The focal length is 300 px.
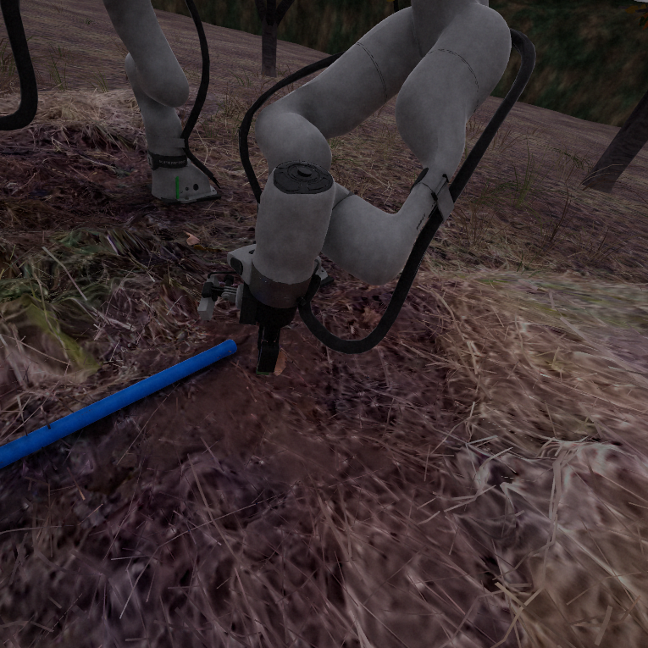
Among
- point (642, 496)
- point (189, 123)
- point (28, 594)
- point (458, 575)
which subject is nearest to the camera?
point (28, 594)

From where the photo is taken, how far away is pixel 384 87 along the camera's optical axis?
0.548 metres

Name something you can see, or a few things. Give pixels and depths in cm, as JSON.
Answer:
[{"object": "blue pole", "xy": [146, 388], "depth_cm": 49.5}]

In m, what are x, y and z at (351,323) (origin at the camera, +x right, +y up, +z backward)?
(0.071, 0.002, -0.760)

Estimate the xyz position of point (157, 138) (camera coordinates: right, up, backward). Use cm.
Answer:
(-52.0, 58.1, -93.5)

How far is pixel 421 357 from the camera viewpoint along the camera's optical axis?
68.4cm

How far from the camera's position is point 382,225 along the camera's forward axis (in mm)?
380

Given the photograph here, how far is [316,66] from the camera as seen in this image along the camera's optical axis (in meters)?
0.599

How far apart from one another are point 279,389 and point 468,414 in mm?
358

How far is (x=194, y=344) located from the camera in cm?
61.0

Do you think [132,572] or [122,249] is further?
[122,249]

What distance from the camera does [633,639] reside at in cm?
35.1

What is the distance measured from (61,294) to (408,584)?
2.568 feet

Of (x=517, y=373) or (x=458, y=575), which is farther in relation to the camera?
(x=517, y=373)

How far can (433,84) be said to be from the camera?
400mm

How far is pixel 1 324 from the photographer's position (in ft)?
1.596

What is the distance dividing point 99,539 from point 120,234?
61.5cm

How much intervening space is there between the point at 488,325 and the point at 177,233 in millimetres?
922
